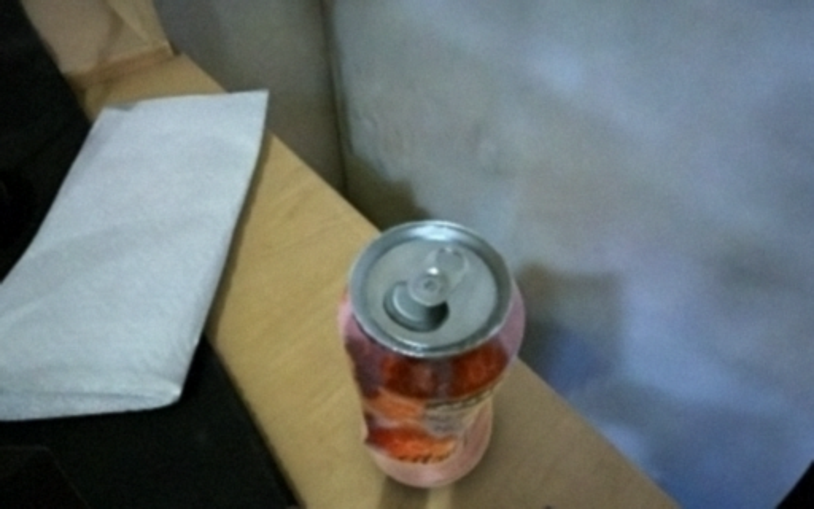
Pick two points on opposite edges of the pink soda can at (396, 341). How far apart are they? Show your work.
True span ≈ 5.7 cm
Opposite edges: (338, 323), (505, 377)
Span in pixels = √((505 − 338)² + (377 − 323)²) = 176 px
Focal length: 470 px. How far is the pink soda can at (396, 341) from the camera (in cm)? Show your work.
Distance = focal length × true span / span in pixels = 470 × 5.7 / 176 = 15.2 cm
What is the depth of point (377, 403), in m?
0.162
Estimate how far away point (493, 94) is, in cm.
65.1
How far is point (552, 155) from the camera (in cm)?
62.4
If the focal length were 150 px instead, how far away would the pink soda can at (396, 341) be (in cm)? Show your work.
Distance = focal length × true span / span in pixels = 150 × 5.7 / 176 = 4.9 cm
